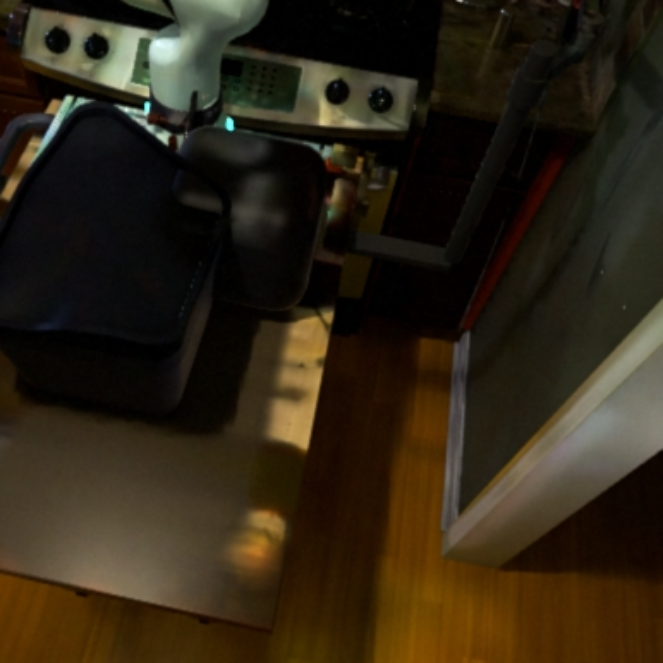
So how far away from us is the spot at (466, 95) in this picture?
Its depth is about 1.37m.
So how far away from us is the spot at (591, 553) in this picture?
Its depth is about 1.90m.
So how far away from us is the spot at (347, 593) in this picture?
Its depth is about 1.77m.
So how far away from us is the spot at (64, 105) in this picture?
Its depth is about 1.32m.
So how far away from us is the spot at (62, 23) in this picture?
Its depth is about 1.34m.
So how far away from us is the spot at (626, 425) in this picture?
Its depth is about 1.12m.
